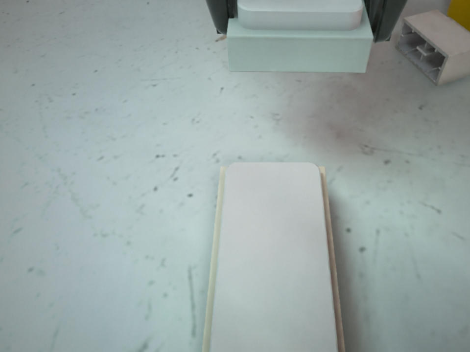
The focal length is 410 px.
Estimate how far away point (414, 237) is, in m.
0.131
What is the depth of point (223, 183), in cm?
12.0
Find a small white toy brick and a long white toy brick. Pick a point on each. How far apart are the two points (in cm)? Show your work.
Small white toy brick: at (433, 35), depth ≈ 17.6 cm
Long white toy brick: at (257, 225), depth ≈ 10.5 cm
Offset across the image ≈ 10.3 cm
Depth offset = 17.6 − 10.5 = 7.1 cm
Total distance = √(offset across the image² + depth offset²) = √(10.3² + 7.1²) = 12.5 cm
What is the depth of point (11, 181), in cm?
14.3
